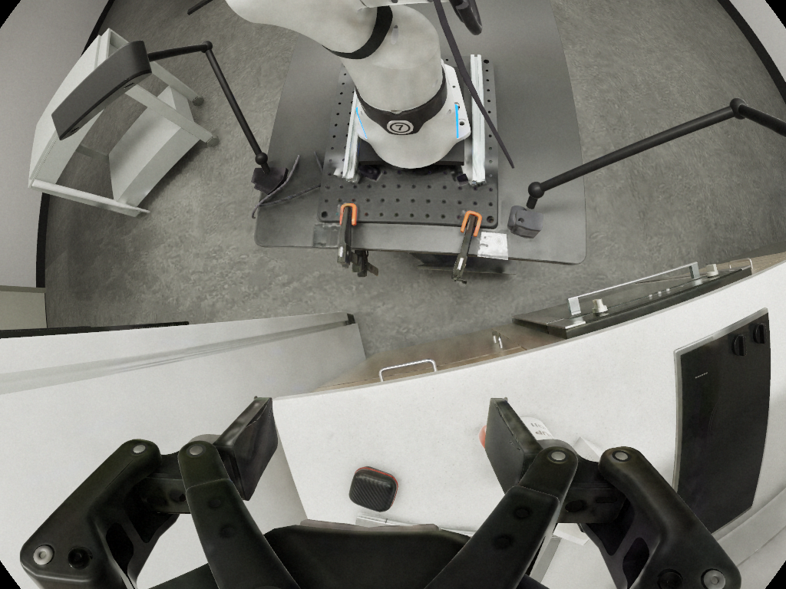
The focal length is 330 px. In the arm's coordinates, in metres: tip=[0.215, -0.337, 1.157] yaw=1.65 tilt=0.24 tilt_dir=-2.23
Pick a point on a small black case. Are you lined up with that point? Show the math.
Small black case: pixel (373, 497)
Where the gripper would land: (444, 316)
Error right in the picture ≈ -0.083 m
Error up in the picture ≈ -0.257 m
Picture right, in the arm's axes = (cos(yaw), sin(yaw)) = (cos(1.65), sin(1.65)) = (-0.079, 0.997)
Picture up, in the arm's axes = (-sin(yaw), cos(yaw)) = (-0.997, -0.079)
Move = error right * picture right + error up * picture up = -0.083 * (-0.079, 0.997) + (-0.257) * (-0.997, -0.079) = (0.263, -0.062) m
Goal = tip + move = (0.215, -0.337) + (0.263, -0.062) = (0.478, -0.399) m
Length of the move = sqrt(0.263^2 + (-0.062)^2) = 0.270 m
Lined up (within 0.02 m)? 0.270 >= 0.02, so no
